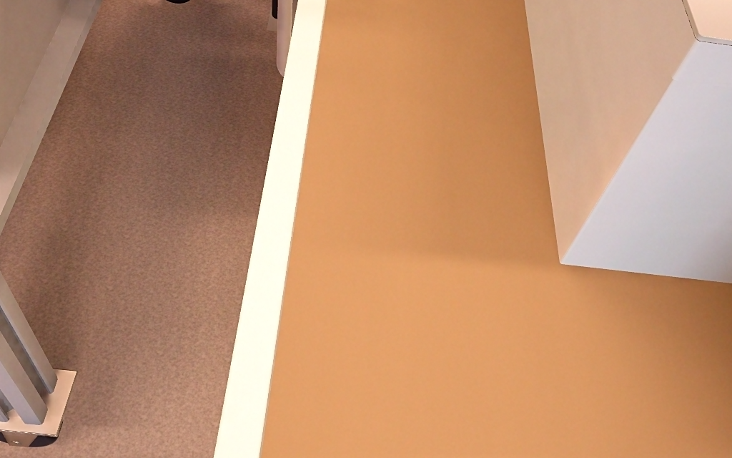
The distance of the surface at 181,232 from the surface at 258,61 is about 288mm.
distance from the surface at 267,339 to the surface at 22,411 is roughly 389mm
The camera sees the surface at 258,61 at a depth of 931mm.
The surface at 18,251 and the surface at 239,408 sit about 610mm from each other.
